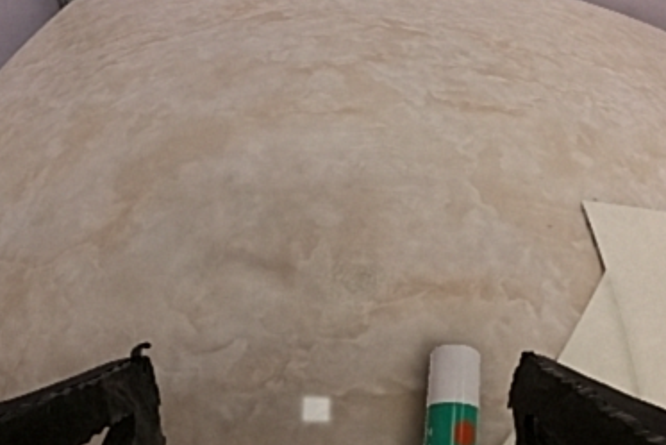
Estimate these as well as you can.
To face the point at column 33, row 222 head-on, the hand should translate 19.4 cm to the left and 0.3 cm up.
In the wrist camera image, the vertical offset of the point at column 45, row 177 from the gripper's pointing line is 2.5 cm up.
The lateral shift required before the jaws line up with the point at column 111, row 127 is 16.7 cm to the left.
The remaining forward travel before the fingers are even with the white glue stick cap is 5.1 cm.
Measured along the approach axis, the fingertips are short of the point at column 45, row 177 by 15.3 cm.
